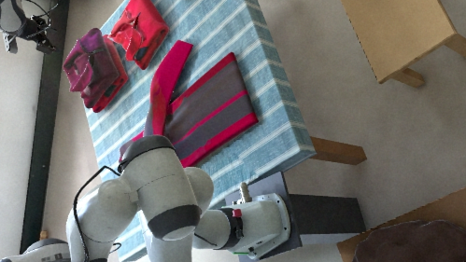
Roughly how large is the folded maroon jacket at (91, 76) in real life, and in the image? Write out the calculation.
Actual size ≈ 24.0 cm
Endpoints: (77, 40), (100, 96)
Size in pixels = sqrt((100 - 77)^2 + (96 - 40)^2) = 61 px
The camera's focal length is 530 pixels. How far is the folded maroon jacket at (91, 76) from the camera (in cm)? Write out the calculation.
Depth = focal length * actual size / size in pixels = 530 * 24.0 / 61 = 208.5 cm
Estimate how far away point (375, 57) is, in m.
1.630
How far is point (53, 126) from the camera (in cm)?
338.7
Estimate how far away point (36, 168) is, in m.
3.346
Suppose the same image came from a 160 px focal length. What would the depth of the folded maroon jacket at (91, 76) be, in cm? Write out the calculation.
Depth = focal length * actual size / size in pixels = 160 * 24.0 / 61 = 63.0 cm
